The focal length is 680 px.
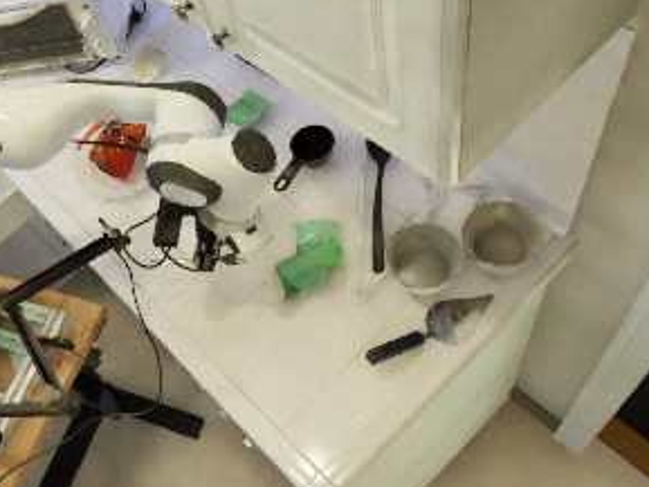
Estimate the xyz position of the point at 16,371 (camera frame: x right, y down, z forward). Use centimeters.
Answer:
(-63.3, 26.3, 132.9)

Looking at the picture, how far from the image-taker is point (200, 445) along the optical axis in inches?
80.49

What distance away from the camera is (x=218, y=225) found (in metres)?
1.02

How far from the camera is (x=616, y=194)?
1070mm

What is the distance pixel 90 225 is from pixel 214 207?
504 millimetres

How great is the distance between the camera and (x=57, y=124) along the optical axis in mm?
905

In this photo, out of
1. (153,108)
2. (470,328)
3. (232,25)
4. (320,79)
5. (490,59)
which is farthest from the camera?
(470,328)

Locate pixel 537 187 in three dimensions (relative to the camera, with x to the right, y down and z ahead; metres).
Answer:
(0.352, -0.093, 1.194)

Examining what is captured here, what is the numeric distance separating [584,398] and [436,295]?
61.9cm

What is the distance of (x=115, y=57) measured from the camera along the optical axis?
161.6 centimetres

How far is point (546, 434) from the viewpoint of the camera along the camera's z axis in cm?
195.2

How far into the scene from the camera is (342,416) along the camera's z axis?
3.655 ft

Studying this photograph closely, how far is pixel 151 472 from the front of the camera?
2.02 metres

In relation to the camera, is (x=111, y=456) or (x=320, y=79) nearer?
(x=320, y=79)

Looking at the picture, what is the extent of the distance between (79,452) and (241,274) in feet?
3.44

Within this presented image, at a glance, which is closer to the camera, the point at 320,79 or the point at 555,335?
the point at 320,79

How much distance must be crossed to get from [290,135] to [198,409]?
1.06m
